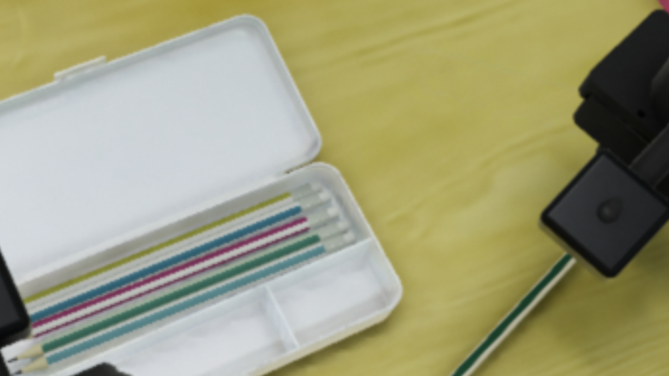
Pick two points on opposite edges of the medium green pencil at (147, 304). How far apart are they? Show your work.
Real size ~ 18.8 cm
Opposite edges: (8, 361), (348, 223)
Size in the image = sqrt((348 - 8)**2 + (361 - 223)**2) = 367 px
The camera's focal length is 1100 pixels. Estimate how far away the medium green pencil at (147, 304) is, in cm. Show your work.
Distance from the camera = focal length * real size / size in the image = 1100 * 18.8 / 367 = 56.3 cm
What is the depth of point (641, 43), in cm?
52.3
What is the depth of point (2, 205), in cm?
55.0
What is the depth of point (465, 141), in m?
0.617
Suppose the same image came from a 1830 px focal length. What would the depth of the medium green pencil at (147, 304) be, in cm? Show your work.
Distance from the camera = focal length * real size / size in the image = 1830 * 18.8 / 367 = 93.7 cm
